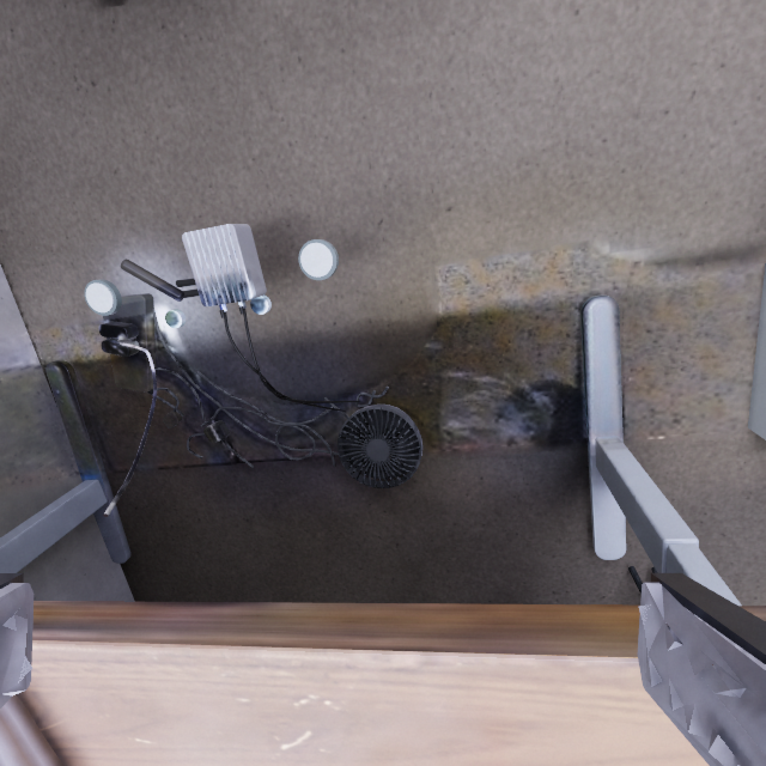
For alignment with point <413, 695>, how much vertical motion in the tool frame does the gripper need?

9.0 centimeters down.

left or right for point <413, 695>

Right.

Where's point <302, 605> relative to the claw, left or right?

Left.

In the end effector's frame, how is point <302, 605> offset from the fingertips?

3.0 centimeters left, 6.6 centimeters down, 13.6 centimeters forward.

